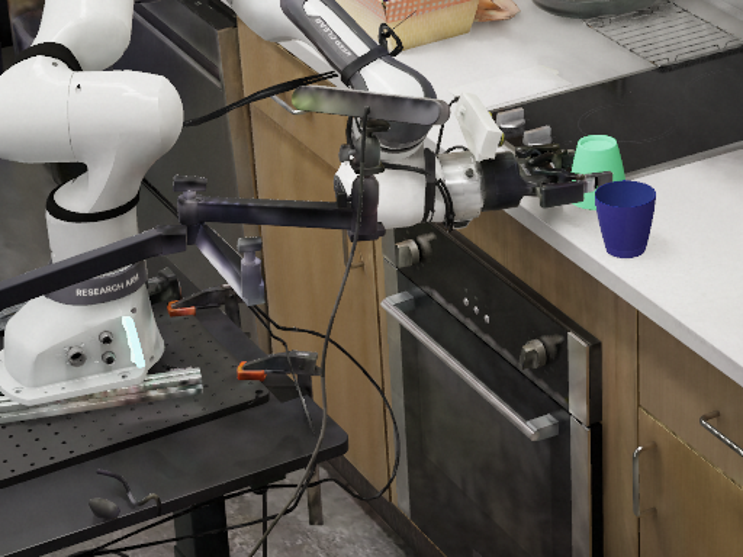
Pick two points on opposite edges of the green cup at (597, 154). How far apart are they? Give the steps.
True size ≈ 5.9 cm
Edges: (576, 150), (620, 160)
Size in the image = √((620 - 576)² + (160 - 150)²) = 45 px
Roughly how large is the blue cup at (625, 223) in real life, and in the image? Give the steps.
True size ≈ 10.2 cm
Edges: (625, 179), (625, 257)
Size in the image = 257 - 179 = 78 px
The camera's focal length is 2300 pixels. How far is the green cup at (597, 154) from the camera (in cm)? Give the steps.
Distance from the camera = focal length · true size / size in the image = 2300 · 5.9 / 45 = 301.6 cm
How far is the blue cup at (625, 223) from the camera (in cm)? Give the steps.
Distance from the camera = focal length · true size / size in the image = 2300 · 10.2 / 78 = 300.8 cm
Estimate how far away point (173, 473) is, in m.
2.77
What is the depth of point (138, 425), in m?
2.85
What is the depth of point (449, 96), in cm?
339.6
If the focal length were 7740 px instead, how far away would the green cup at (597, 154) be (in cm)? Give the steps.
Distance from the camera = focal length · true size / size in the image = 7740 · 5.9 / 45 = 1014.8 cm
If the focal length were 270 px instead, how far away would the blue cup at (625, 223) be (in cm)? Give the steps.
Distance from the camera = focal length · true size / size in the image = 270 · 10.2 / 78 = 35.3 cm
